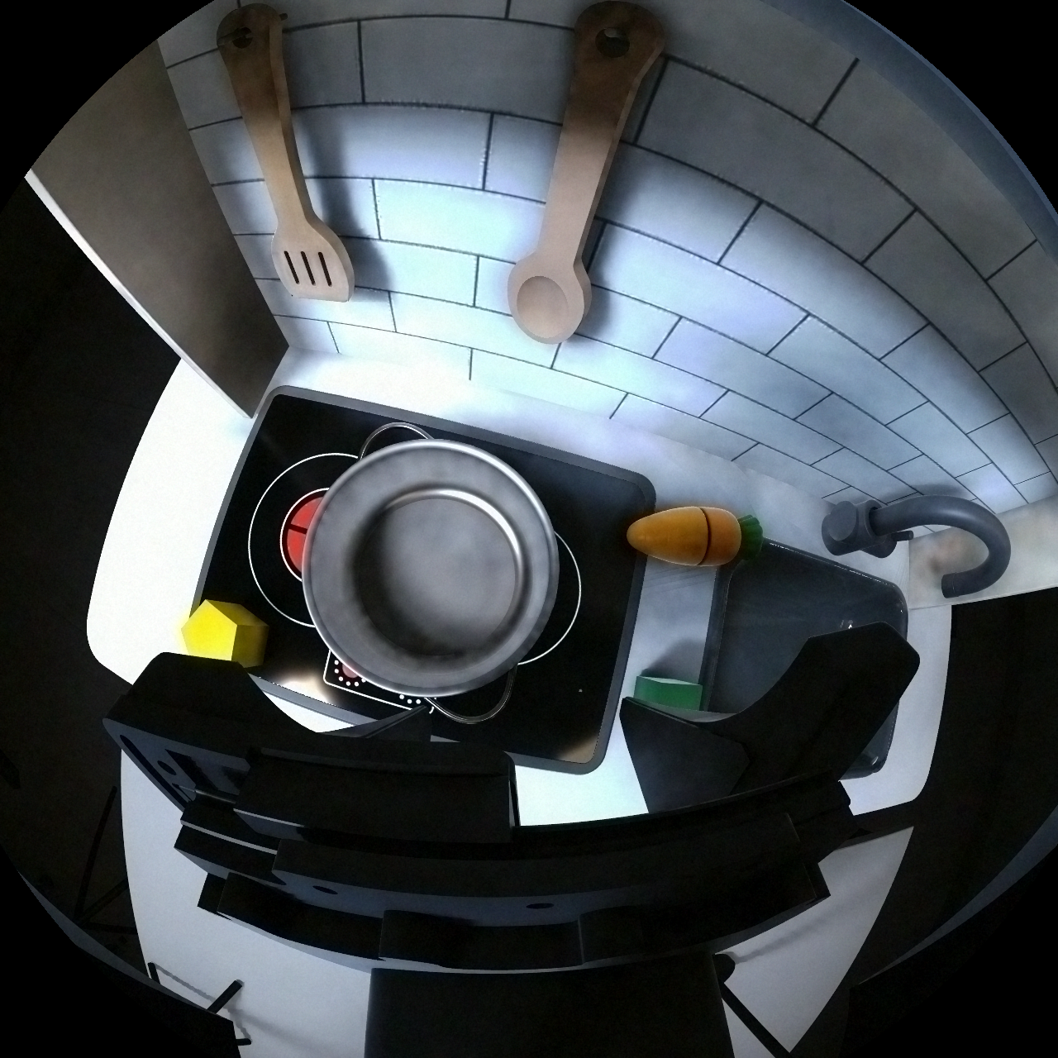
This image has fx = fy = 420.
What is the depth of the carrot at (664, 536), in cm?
25.0
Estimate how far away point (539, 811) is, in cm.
21.8
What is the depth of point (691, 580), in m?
0.264
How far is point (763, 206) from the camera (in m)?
0.104
